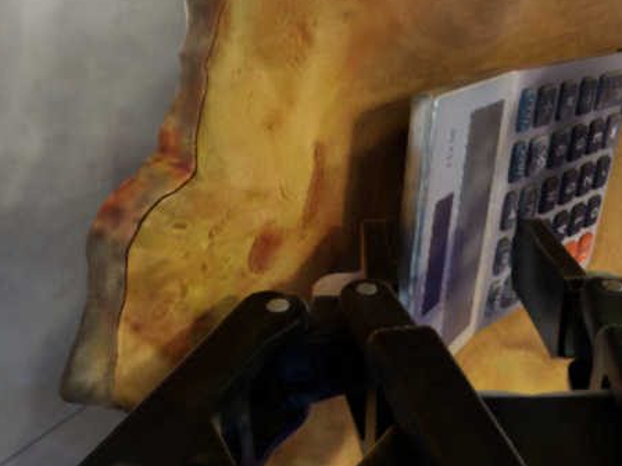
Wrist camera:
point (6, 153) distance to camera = 14 centimeters
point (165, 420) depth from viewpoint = 9 centimeters
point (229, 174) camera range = 11 centimeters
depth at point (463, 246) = 18 centimeters
